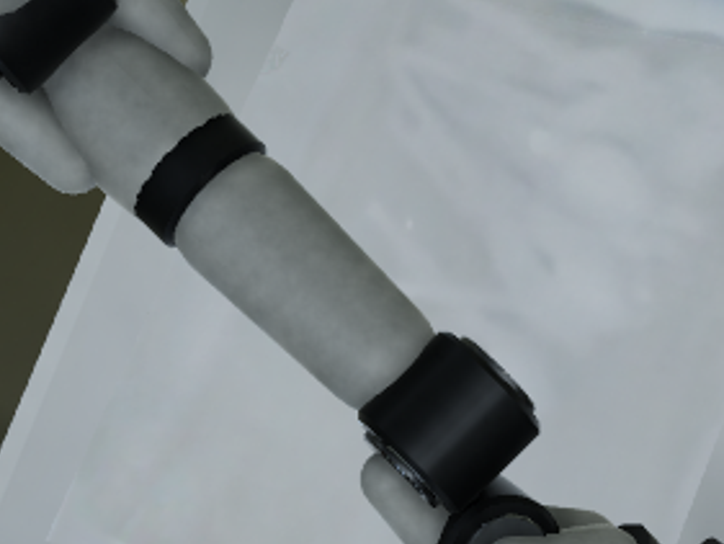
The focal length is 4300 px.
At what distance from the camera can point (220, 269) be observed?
1919mm

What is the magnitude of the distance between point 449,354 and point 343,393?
5.4 cm

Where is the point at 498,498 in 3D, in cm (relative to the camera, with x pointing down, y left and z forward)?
(10.0, -6.0, 189.6)

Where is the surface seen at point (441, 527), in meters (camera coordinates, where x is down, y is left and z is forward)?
(0.113, -0.035, 1.899)

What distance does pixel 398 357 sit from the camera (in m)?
1.89

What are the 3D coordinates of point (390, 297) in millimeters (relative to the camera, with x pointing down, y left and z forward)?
(11, -13, 1904)

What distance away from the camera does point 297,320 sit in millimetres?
1903

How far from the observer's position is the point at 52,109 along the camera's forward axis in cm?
194.5

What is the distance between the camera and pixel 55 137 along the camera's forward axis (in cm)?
194.2

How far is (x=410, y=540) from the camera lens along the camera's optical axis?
190.2 cm

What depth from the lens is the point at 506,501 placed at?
1896 mm

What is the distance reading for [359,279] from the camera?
1.90 metres

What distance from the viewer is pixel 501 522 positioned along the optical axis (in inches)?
74.51
